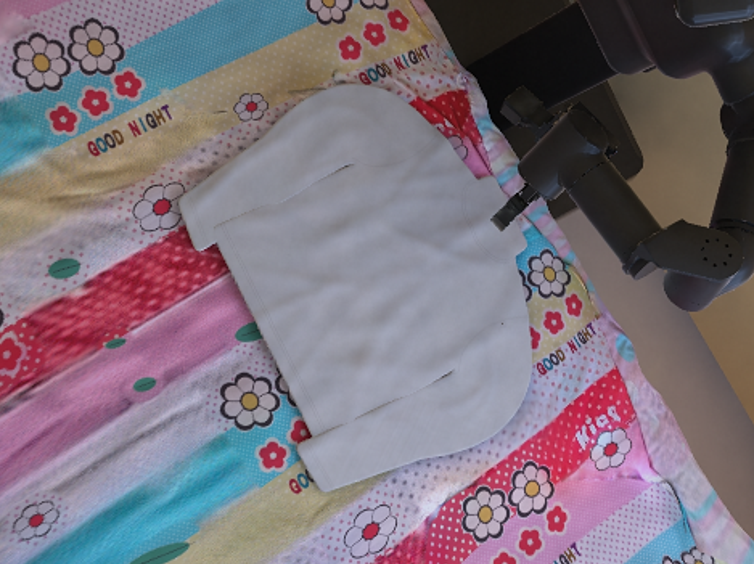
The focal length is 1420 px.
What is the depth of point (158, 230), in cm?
214.8
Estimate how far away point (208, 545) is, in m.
2.096
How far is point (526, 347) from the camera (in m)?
2.411
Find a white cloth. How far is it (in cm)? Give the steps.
Pixel: (351, 354)
Endpoints: (291, 107), (464, 449)
Span in pixels = √((464 - 291)² + (449 - 107)²) = 383 px
Real span ≈ 61.8 cm
Distance = focal length × real span / span in pixels = 1420 × 61.8 / 383 = 229.1 cm
